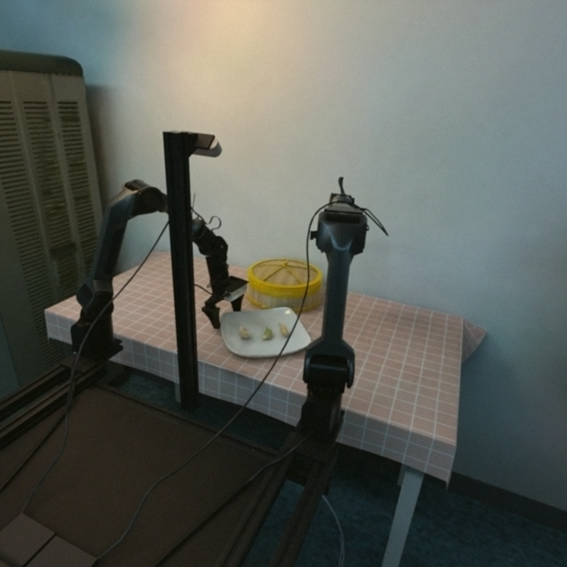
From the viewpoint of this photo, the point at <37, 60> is one hundred thirty-one centimetres away.
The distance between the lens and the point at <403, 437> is eighty-eight centimetres.
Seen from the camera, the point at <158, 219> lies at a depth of one hundred seventy-one centimetres.
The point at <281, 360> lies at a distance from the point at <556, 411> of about ninety-seven centimetres.
